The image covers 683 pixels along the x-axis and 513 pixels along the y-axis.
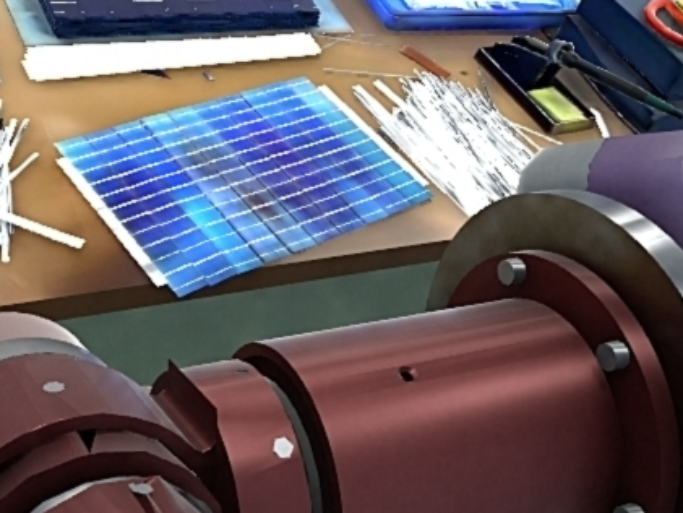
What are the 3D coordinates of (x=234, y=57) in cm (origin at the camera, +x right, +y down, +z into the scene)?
(-11.7, -21.6, 116.6)

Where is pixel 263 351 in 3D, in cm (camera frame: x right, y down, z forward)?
(-2.7, 3.3, 37.7)

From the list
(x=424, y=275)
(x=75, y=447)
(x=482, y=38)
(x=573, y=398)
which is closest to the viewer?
(x=75, y=447)

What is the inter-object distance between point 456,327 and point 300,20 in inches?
35.42

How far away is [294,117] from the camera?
1.129m

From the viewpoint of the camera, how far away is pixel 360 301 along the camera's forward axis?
204.9 cm

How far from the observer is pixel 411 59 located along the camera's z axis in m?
1.279

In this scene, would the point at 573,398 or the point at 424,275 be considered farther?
the point at 424,275

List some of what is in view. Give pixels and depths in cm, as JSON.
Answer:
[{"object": "solar cell sheet", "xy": [133, 163], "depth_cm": 100.5}]

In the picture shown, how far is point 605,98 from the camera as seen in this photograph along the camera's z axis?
1.345 meters

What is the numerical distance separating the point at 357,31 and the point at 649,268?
0.945 metres

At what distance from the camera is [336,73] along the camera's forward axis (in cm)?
121.4

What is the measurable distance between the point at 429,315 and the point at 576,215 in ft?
0.222

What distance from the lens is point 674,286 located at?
0.382 m

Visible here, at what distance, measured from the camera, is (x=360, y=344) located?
1.242 ft

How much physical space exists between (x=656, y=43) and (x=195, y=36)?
1.777ft

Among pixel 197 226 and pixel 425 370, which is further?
pixel 197 226

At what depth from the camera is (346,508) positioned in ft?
1.125
